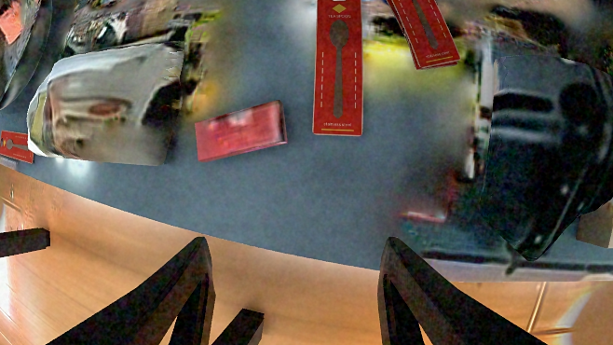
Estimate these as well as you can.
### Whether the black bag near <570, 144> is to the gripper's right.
yes

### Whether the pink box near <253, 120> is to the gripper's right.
no

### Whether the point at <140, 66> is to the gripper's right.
no

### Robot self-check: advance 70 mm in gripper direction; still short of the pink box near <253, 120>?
yes

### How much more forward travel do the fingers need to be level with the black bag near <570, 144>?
Estimated 5 cm.

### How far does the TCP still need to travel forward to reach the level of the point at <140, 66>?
21 cm forward.

